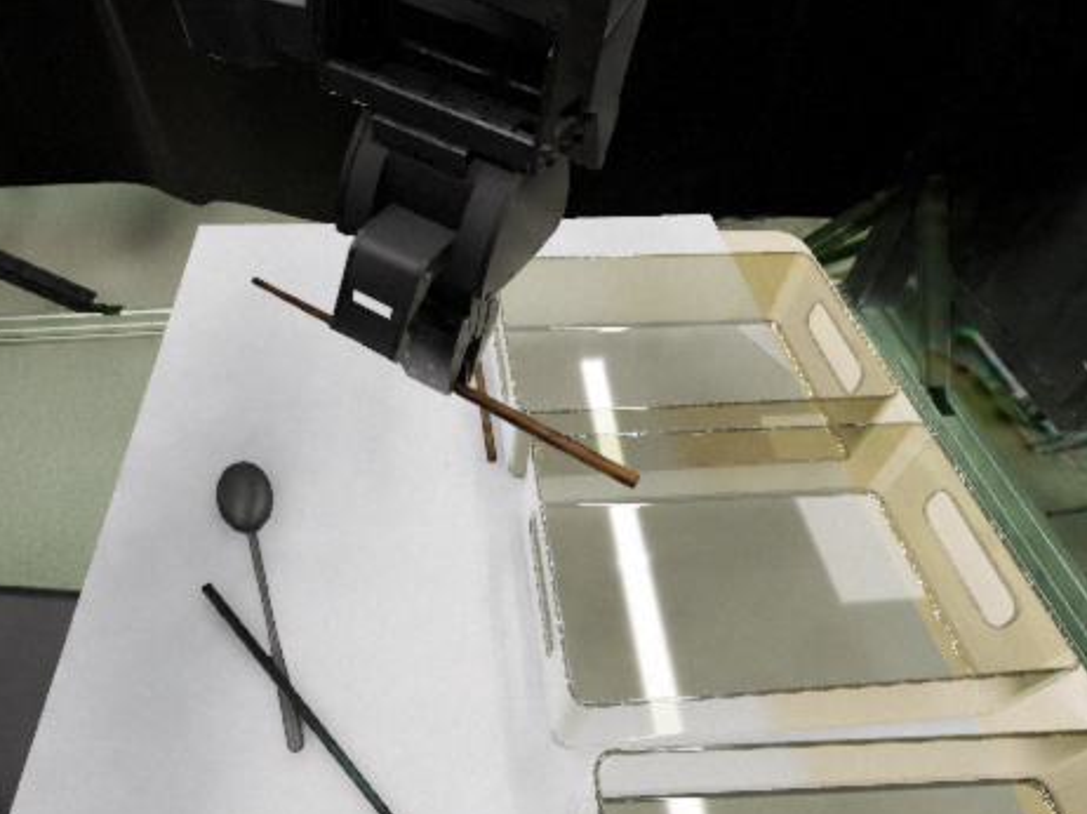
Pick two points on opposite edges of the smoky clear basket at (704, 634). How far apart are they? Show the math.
True size ≈ 27.1 cm
Edges: (532, 595), (1015, 556)
Size in the image = √((1015 − 532)² + (595 − 556)²) = 485 px
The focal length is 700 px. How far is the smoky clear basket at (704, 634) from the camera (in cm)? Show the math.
Depth = focal length × true size ÷ size in the image = 700 × 27.1 ÷ 485 = 39.1 cm
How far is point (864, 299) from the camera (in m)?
1.558
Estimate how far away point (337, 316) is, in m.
0.284
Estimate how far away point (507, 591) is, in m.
0.438
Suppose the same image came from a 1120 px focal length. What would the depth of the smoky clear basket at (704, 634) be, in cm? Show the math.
Depth = focal length × true size ÷ size in the image = 1120 × 27.1 ÷ 485 = 62.6 cm
